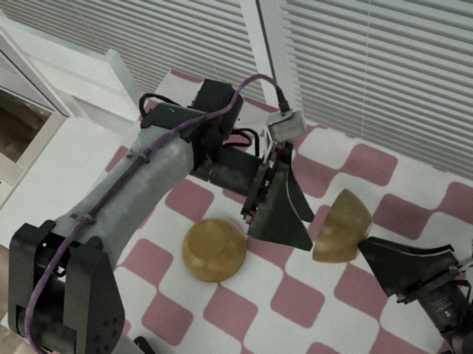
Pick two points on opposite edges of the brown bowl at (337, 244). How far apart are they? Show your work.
Actual size ≈ 10.3 cm
Edges: (329, 263), (359, 199)
Size in pixels = √((359 - 329)² + (263 - 199)²) = 71 px
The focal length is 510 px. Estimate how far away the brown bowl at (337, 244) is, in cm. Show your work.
Distance from the camera = focal length · actual size / size in pixels = 510 · 10.3 / 71 = 74.0 cm
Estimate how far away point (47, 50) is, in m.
1.150
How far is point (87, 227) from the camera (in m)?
0.469
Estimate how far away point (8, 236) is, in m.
1.386
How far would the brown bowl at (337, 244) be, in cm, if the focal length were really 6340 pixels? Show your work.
Distance from the camera = focal length · actual size / size in pixels = 6340 · 10.3 / 71 = 919.7 cm
